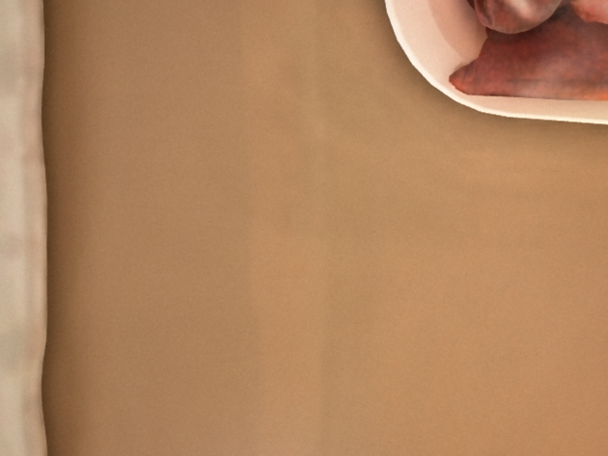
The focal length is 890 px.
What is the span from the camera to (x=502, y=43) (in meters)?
0.173

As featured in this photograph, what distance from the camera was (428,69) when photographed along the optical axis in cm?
16.9

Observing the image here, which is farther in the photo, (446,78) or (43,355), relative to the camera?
(43,355)

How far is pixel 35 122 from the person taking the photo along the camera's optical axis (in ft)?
0.567

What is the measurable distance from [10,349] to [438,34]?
107 millimetres

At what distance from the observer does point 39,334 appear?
7.31 inches

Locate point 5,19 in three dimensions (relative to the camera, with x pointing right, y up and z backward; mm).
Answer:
(-55, 38, -164)

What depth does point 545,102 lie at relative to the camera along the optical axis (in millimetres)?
174

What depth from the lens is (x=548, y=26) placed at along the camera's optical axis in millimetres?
173

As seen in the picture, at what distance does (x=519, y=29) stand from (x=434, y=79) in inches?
0.72

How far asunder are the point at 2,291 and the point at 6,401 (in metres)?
0.025

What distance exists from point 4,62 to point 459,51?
0.085m

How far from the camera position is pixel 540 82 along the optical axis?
0.548ft

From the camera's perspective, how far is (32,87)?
0.557 feet

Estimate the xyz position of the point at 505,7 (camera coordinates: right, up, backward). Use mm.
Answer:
(38, 41, -166)

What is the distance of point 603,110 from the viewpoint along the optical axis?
0.176m

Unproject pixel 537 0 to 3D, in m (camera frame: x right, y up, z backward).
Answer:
(0.044, 0.043, -0.166)

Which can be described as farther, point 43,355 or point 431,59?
point 43,355
